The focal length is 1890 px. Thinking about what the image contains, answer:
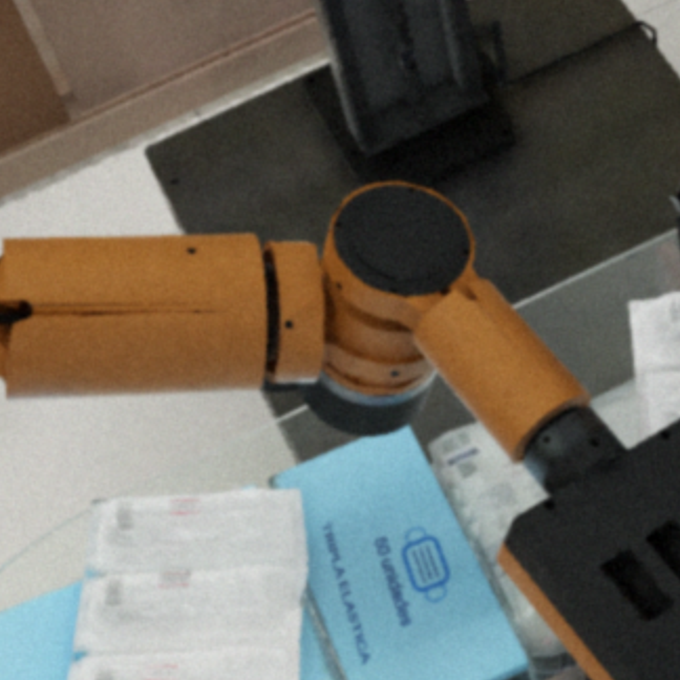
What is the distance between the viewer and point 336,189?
6.430ft

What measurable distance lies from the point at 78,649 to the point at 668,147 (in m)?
0.970

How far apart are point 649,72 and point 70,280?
1.127m

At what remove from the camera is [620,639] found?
865 millimetres

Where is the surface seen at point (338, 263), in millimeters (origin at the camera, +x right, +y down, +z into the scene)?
(0, -40, 976)

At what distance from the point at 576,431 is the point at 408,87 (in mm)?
1011

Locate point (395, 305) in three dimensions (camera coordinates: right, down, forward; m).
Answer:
(0.029, -0.018, 0.972)

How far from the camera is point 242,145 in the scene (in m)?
2.012

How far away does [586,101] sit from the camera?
1.962 m

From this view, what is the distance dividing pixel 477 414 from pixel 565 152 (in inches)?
40.31

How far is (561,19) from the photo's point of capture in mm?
2024

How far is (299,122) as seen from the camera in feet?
6.609

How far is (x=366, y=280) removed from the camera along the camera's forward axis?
38.18 inches

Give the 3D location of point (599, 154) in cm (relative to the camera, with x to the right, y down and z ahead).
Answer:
(26.6, -19.1, 192.4)

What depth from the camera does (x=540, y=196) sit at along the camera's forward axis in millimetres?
1911

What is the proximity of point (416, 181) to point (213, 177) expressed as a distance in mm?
223

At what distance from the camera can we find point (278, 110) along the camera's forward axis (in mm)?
2028

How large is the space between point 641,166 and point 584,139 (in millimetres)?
69
